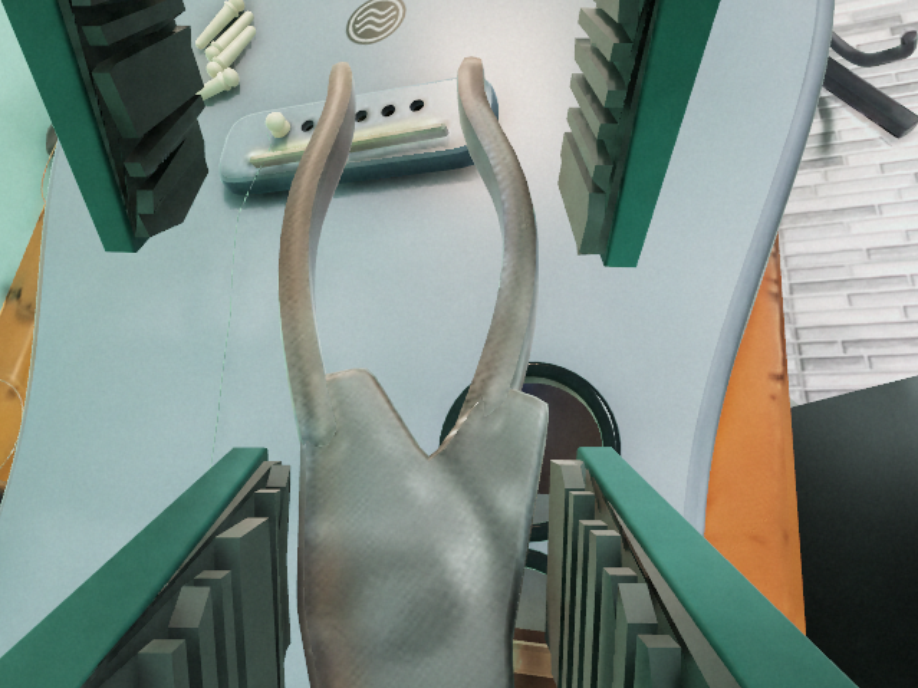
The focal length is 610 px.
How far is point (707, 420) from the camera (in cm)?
14.9
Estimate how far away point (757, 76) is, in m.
0.180
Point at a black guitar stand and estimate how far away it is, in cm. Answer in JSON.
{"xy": [867, 96], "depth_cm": 91.5}
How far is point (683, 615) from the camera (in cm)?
4.0
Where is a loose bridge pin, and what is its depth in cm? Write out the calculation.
Location: (226, 58)
Edge pixels: (208, 74), (254, 28)
Apparent size = √((254 - 208)² + (74 - 28)²) = 65 px
True size ≈ 2.9 cm
Depth = focal length · true size / apparent size = 610 · 2.9 / 65 = 27.2 cm
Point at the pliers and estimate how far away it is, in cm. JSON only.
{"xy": [417, 570], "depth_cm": 6.8}
